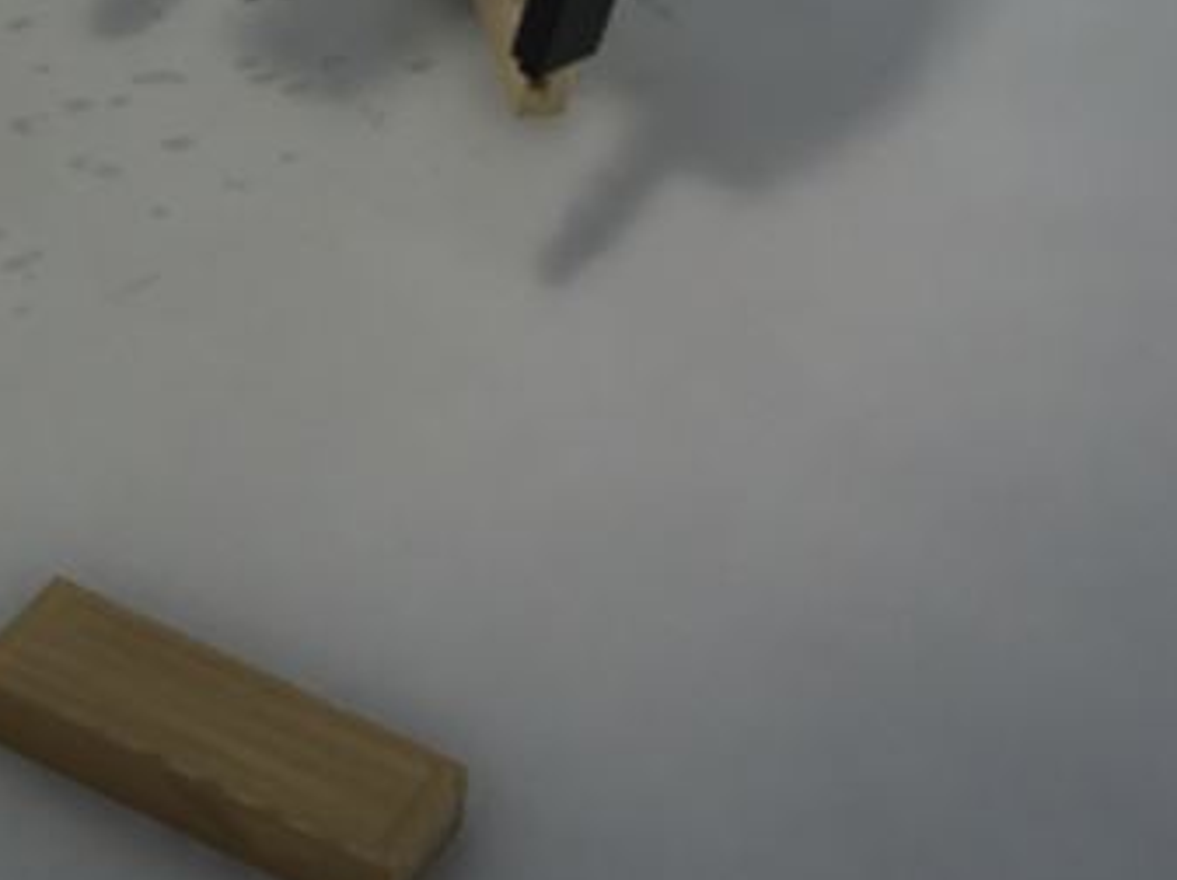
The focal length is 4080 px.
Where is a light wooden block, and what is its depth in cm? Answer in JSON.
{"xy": [123, 717], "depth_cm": 55.2}
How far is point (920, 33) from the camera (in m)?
0.72
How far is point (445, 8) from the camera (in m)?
0.70
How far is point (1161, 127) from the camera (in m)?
0.71
